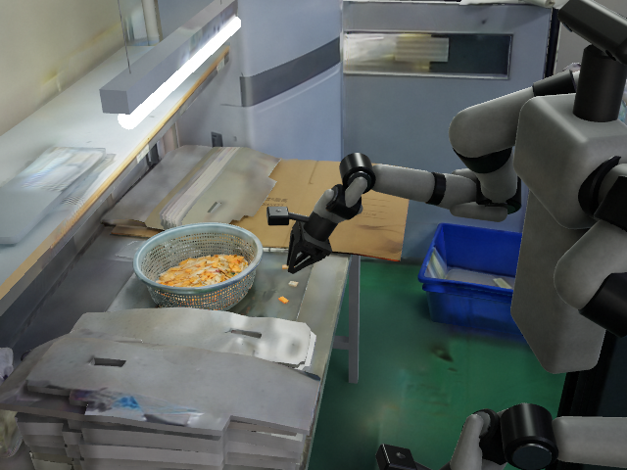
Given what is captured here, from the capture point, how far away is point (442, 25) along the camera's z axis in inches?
98.23

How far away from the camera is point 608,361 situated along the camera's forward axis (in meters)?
1.194

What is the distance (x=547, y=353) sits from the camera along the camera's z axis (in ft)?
3.696

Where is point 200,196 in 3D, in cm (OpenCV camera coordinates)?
(-29.0, -9.9, 184.6)

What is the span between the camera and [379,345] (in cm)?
256.4

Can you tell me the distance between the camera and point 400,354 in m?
2.518

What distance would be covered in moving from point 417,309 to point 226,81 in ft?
3.914

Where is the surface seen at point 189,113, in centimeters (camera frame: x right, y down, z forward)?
(-37.1, -36.5, 215.5)

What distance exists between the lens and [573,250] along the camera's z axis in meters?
0.904

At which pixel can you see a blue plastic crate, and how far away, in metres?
(456,245), 2.880 metres

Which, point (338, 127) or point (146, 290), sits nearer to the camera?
point (146, 290)

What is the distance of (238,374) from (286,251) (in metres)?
0.635

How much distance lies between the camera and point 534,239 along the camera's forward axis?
1126 mm

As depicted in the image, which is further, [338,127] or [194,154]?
[338,127]

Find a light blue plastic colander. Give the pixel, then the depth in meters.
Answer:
(254, 242), 1.547 meters

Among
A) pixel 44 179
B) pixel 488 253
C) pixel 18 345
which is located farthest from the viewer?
pixel 488 253

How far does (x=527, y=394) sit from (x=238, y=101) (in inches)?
51.76

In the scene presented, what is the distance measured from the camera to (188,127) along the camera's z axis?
2187 millimetres

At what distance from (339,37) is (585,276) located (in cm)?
159.9
